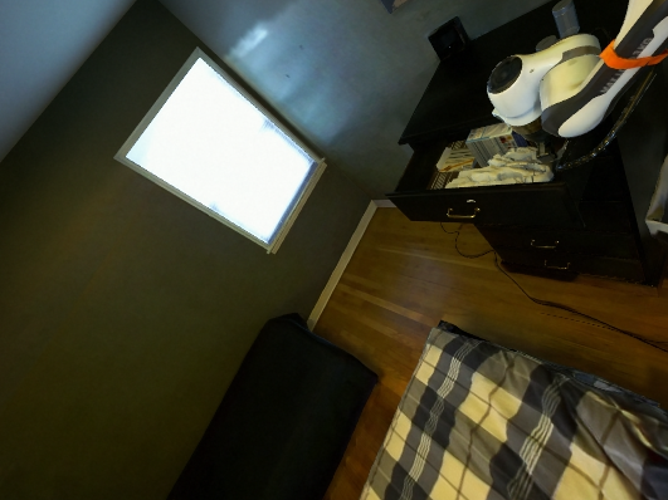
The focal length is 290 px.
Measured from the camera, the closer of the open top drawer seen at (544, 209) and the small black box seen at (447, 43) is the open top drawer.
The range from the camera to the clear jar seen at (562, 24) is eighty centimetres.
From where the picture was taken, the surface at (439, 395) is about one hundred fifteen centimetres away.
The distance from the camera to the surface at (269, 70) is two hundred two centimetres.
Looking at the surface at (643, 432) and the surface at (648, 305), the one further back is the surface at (648, 305).
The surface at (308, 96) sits two hundred six centimetres from the camera.
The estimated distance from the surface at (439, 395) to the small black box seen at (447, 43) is one hundred forty-two centimetres.
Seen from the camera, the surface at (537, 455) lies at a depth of eighty-six centimetres.
